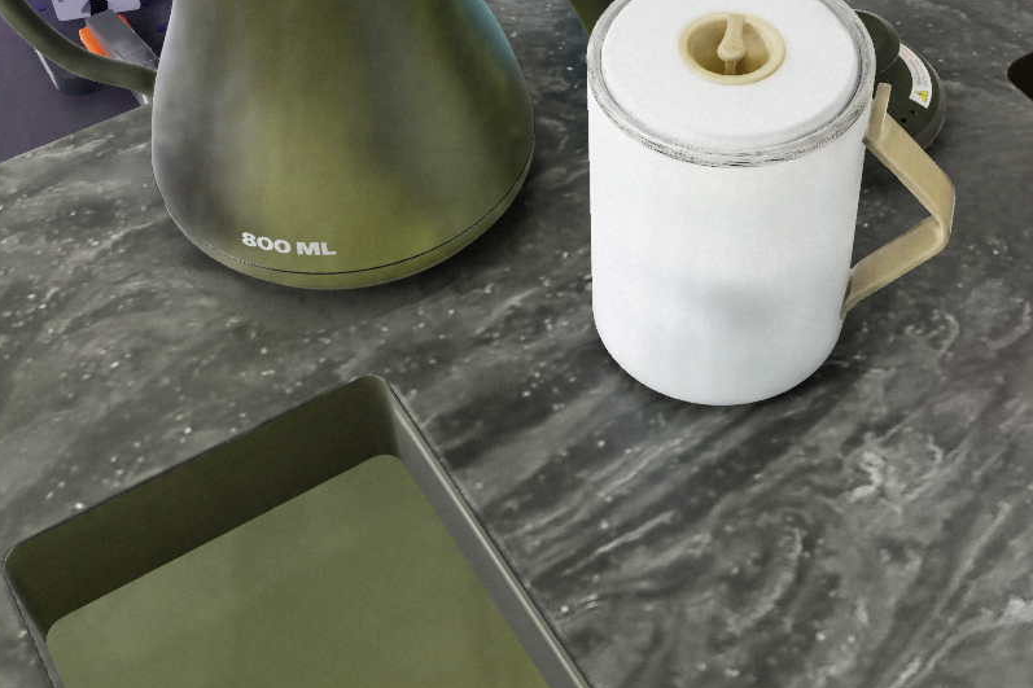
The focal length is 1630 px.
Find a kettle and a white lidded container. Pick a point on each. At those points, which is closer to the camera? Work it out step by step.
Kettle: at (372, 115), depth ~ 57.6 cm
White lidded container: at (757, 242), depth ~ 52.0 cm
Compare the depths: 52.0 < 57.6
Closer: white lidded container
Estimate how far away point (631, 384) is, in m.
0.60
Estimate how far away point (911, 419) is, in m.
0.58
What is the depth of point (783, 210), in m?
0.51
